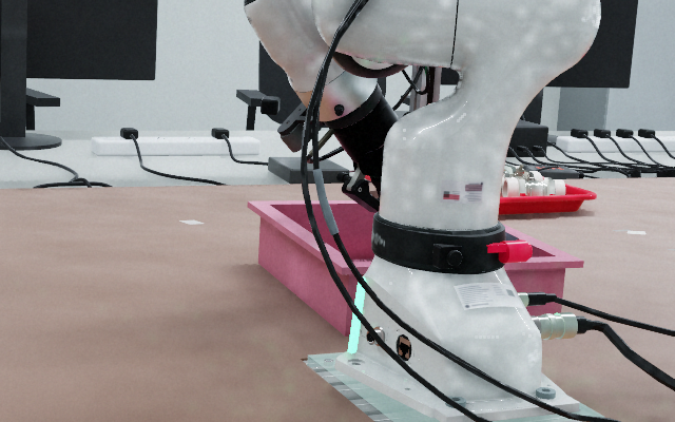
<question>From the camera, how far is point x=552, y=216? (in m) Digits only.</question>
<answer>2.07</answer>
<question>Camera-to-point x=468, y=272 range? (in m) Digits only.</question>
<answer>1.11</answer>
<question>Find the real distance, not the image one, between point x=83, y=73 and point x=485, y=120. (in m) Digits only.</question>
<answer>1.64</answer>
<question>How far does the camera sit from point x=485, y=120? (in m) Digits only.</question>
<answer>1.10</answer>
<question>Tell me the distance between point x=485, y=283 and point x=552, y=216. (in m) Digits only.</question>
<answer>0.99</answer>
<question>Between point x=468, y=272 and point x=224, y=276, what's the distance? (in m) Digits only.</question>
<answer>0.51</answer>
